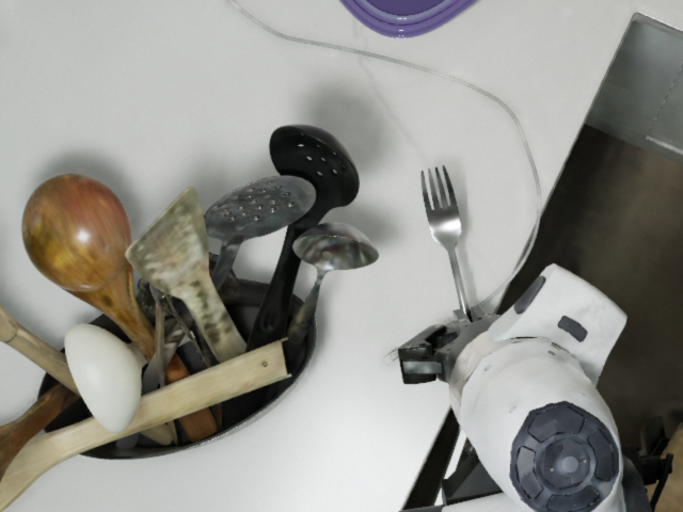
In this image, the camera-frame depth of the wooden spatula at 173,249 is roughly 5 feet.
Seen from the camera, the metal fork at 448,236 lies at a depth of 6 feet.
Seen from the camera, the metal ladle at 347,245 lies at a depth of 6 feet.
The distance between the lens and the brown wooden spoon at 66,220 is 6 feet.
